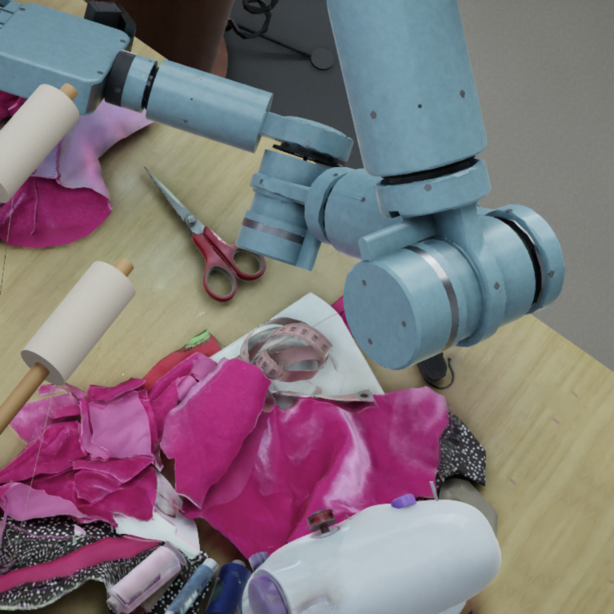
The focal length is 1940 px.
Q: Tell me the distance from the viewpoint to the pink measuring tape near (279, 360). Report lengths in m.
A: 1.6 m
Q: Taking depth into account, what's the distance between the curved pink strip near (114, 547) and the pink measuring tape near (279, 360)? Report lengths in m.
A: 0.2 m
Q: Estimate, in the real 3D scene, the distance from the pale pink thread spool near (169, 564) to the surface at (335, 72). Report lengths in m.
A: 0.9 m
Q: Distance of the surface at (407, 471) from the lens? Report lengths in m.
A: 1.6 m
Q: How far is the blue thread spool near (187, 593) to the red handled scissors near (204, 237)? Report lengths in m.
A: 0.3 m
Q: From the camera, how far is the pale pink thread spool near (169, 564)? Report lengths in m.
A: 1.5 m
